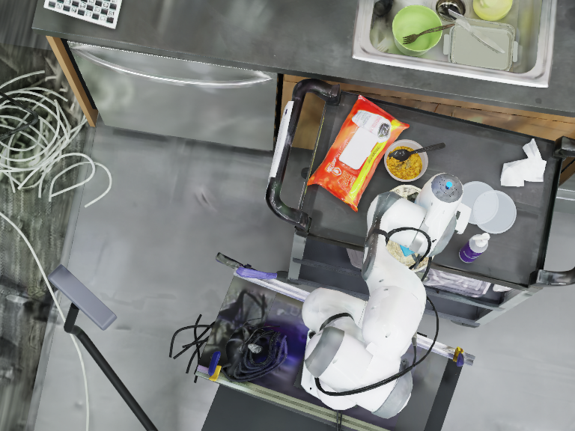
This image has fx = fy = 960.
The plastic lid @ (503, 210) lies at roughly 8.5 ft from the camera.
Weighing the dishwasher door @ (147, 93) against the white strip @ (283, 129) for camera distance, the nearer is the white strip.
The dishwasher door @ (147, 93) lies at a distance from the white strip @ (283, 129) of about 2.1 ft.
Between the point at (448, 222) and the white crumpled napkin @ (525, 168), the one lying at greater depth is the white crumpled napkin @ (525, 168).
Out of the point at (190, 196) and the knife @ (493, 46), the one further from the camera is the point at (190, 196).
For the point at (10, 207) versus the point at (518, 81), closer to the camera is the point at (518, 81).
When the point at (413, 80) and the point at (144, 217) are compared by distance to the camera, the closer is the point at (413, 80).
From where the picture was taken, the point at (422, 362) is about 8.2 ft away.
